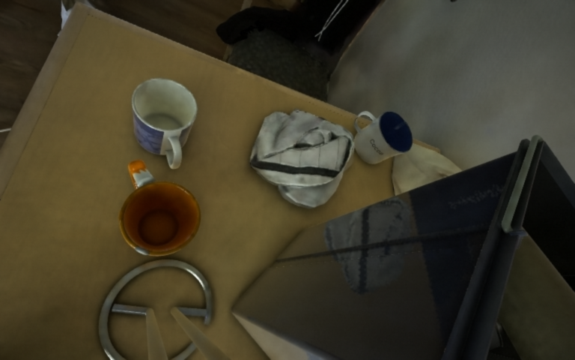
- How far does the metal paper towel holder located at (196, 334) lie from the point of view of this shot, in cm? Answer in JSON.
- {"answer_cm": 20.1}
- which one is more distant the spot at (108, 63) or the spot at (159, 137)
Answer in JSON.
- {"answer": "spot at (108, 63)"}
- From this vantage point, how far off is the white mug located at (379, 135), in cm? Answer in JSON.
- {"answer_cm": 55.3}
